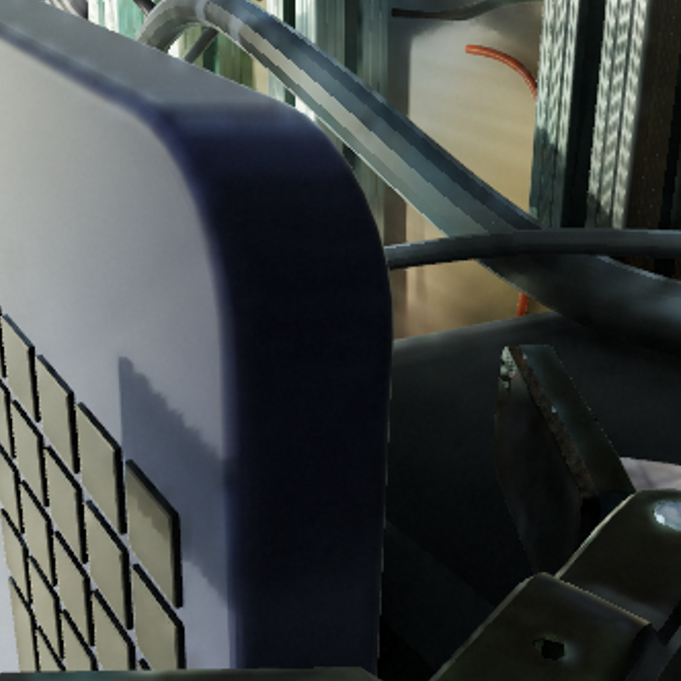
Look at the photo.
Determine whether the cord at 659,300 is positioned farther from the camera than the spot at 302,357. Write 1 for yes and 0 for no. Answer: 1
Determine whether the spot at 339,325 is positioned farther from the camera than the spot at 667,115. Write 1 for yes and 0 for no. Answer: 0
Determine whether the spot at 31,450 is positioned farther from the camera than the spot at 204,333. Write 1 for yes and 0 for no. Answer: 1
Determine whether the spot at 390,347 is positioned farther from the camera than the spot at 39,659. Write 1 for yes and 0 for no. Answer: 0
